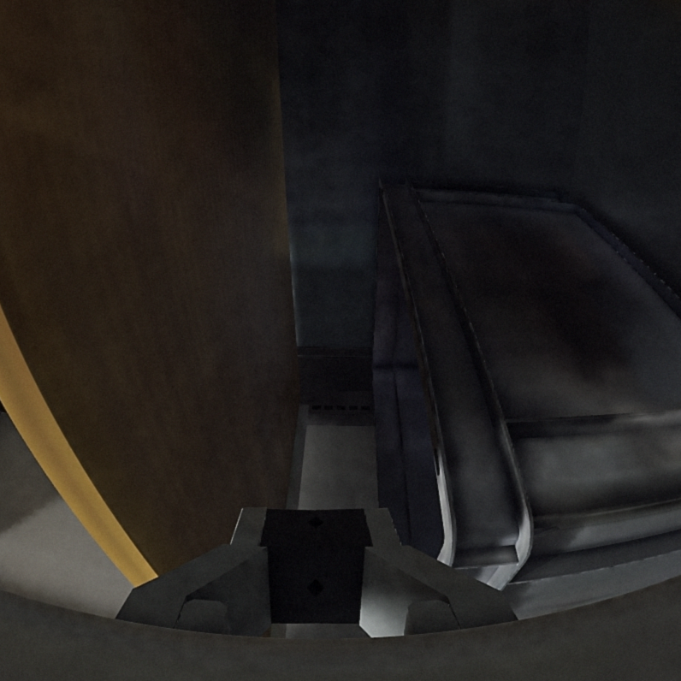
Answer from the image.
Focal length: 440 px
[INFO] camera depth of the spot at pixel (200, 109): 10.3 in
[INFO] distance between the spot at pixel (471, 546) and the spot at pixel (674, 45): 21.8 in
[INFO] closer one (the spot at pixel (471, 546), the spot at pixel (499, 388)): The spot at pixel (471, 546)
[INFO] the spot at pixel (82, 51) or the spot at pixel (275, 302) farther away: The spot at pixel (275, 302)
[INFO] camera range to the spot at pixel (674, 45): 12.5 in
